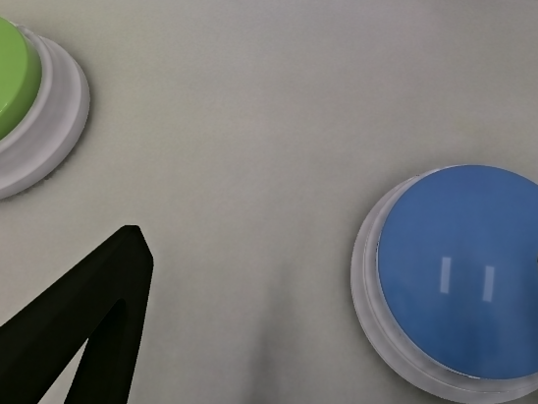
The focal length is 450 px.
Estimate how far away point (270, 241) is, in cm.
18.9
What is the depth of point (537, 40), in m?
0.223
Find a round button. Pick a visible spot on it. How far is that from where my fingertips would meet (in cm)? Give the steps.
Where the fingertips would meet: pixel (343, 240), depth ≈ 10.0 cm
Round button: pixel (487, 223), depth ≈ 14.4 cm
Ahead = object depth − fingertip depth = 14.4 − 10.0 = 4.4 cm
Right of the fingertips ≈ 4.8 cm
Down from the fingertips ≈ 0.2 cm
Straight-line distance = √(ahead² + right² + down²) = √(4.4² + 4.8² + 0.2²) = 6.5 cm
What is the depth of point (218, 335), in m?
0.175
